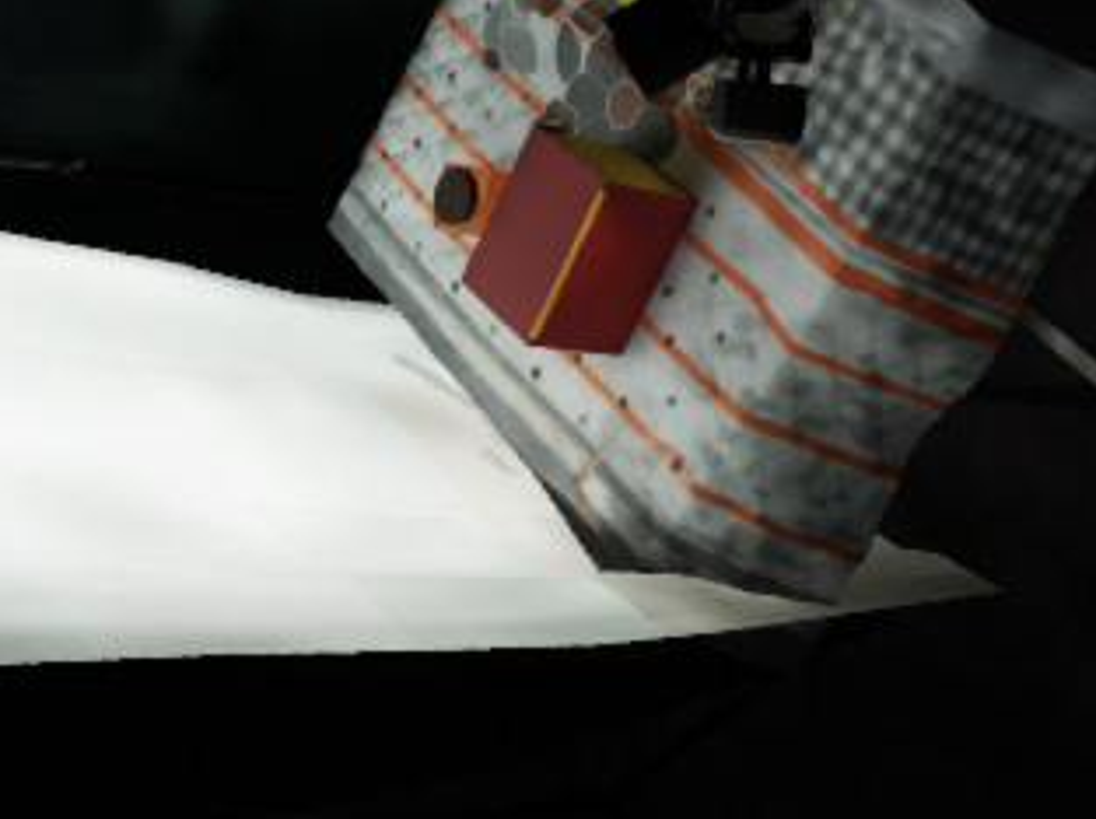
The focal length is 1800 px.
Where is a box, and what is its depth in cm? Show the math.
Position in the image: (611, 243)
Endpoints: (494, 204), (657, 285)
Size in the image = √((657 - 494)² + (285 - 204)²) = 182 px
Actual size ≈ 13.9 cm
Distance from the camera = focal length · actual size / size in the image = 1800 · 13.9 / 182 = 137.5 cm
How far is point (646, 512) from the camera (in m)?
1.36
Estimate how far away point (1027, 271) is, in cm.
127.0
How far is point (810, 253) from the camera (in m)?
1.27
